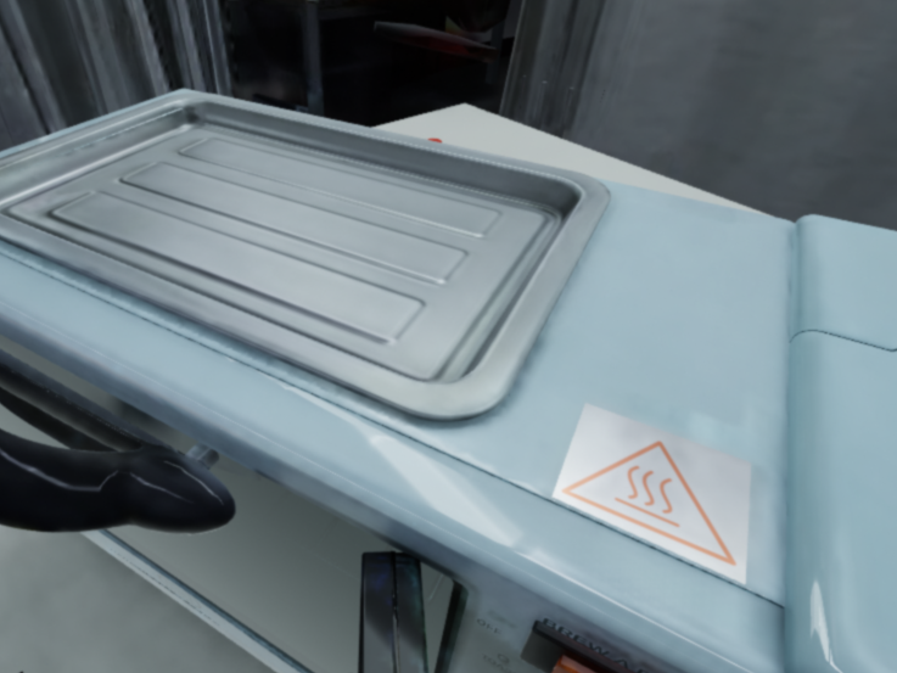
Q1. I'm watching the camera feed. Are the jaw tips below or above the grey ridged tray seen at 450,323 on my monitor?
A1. The jaw tips appear below the grey ridged tray seen at 450,323 in the picture.

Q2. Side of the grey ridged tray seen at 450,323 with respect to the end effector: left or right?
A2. The grey ridged tray seen at 450,323? right.

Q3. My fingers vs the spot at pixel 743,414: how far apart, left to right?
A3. 8.3 centimeters right or so.

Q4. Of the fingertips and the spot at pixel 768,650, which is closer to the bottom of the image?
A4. The spot at pixel 768,650 is closer to the bottom edge than the fingertips.

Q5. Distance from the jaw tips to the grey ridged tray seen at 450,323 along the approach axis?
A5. Still 6.7 centimeters.

